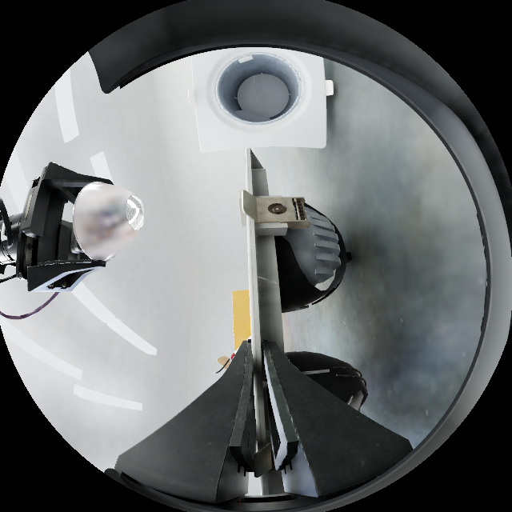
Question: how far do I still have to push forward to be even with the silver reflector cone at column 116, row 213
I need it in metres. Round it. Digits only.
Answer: 0.04

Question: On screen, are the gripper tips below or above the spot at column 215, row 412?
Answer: above

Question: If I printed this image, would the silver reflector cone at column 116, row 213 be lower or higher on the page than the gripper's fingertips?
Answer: higher

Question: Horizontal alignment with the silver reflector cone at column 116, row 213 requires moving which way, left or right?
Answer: left

